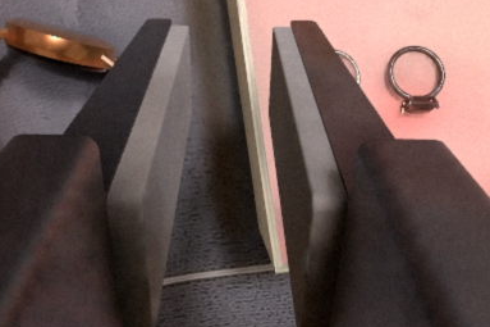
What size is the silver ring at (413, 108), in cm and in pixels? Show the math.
Actual span ~ 2.4 cm
Edges: (415, 46), (415, 113)
Apparent span = 113 - 46 = 67 px
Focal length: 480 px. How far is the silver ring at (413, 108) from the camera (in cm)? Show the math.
Depth = focal length * actual span / apparent span = 480 * 2.4 / 67 = 17.2 cm
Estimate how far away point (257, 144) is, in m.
0.120
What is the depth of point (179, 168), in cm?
7.1
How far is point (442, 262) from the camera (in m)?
0.026
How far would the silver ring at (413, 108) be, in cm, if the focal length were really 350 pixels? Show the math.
Depth = focal length * actual span / apparent span = 350 * 2.4 / 67 = 12.5 cm
